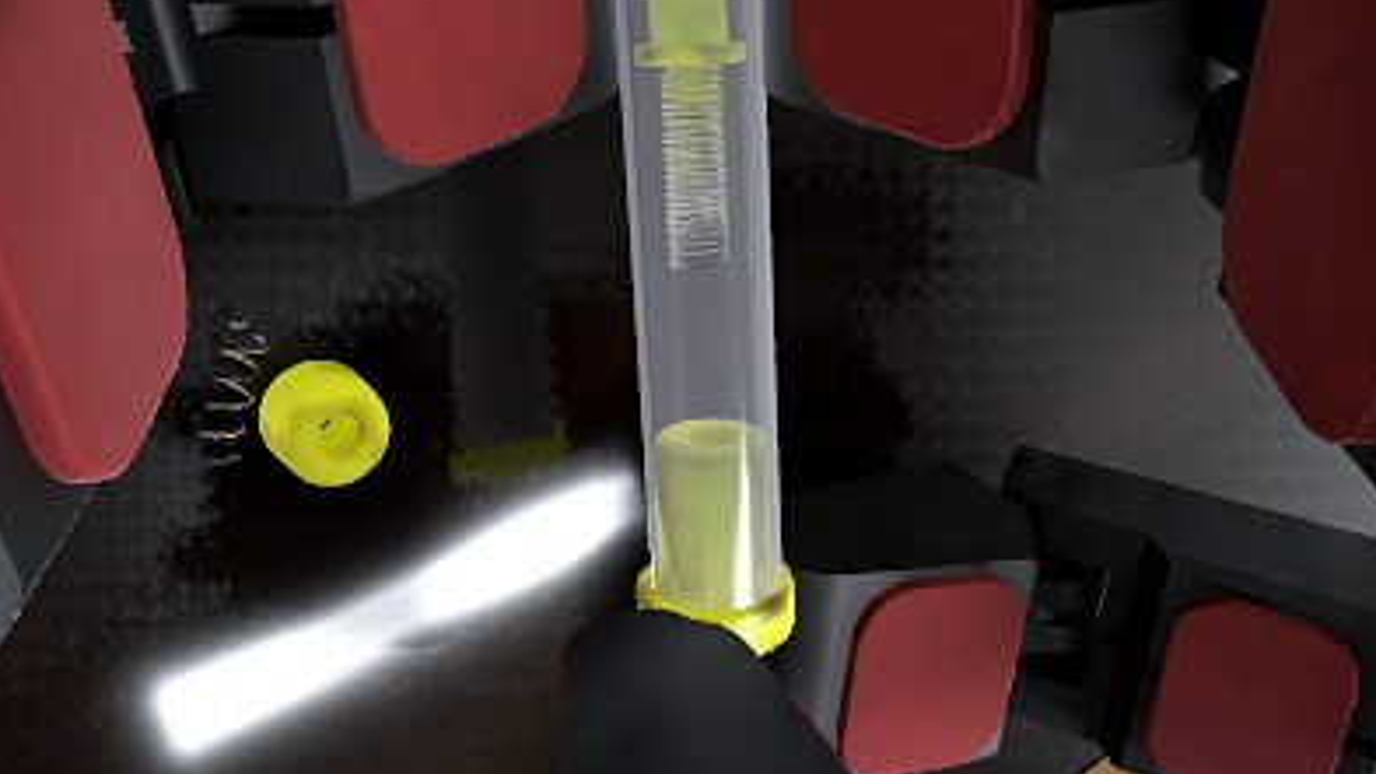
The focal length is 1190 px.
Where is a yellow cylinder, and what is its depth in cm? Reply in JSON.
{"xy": [292, 411], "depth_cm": 15.7}
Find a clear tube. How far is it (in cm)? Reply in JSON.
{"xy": [712, 85], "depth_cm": 14.3}
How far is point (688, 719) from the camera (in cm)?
13.9
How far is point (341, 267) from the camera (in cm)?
16.9
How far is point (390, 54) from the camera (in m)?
0.113
